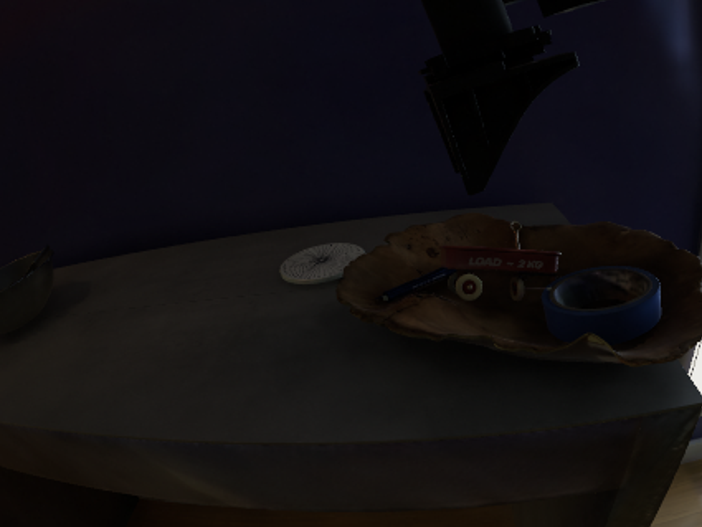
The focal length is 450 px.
how far away is the metal bowl at column 0, row 313 from the camera in this shot
Answer in cm. Answer in JSON.
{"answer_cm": 50.1}
From this vantage point, how far off is the blue tape roll at column 643, row 316 (cm)? Answer in JSON.
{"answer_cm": 25.8}
Camera distance of the white round coaster at column 309, row 268 (cm)? Answer in JSON.
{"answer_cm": 51.6}
How far from the metal bowl at column 0, row 313 is the point at column 270, row 60 (cm)? Answer in JSON.
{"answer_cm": 53.7}
Which is the more distant of the red wagon at column 494, row 258 and the point at column 519, row 22? Answer in JSON.
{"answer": "point at column 519, row 22"}
Tell me how far it is between the white round coaster at column 309, row 268 and the red wagon at column 494, row 258. Answer in cm. Answer in JSON.
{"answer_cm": 23.9}
How far away does the point at column 18, row 204 sit from the point where this was shot (cm)? Answer in JSON.
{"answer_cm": 77.1}
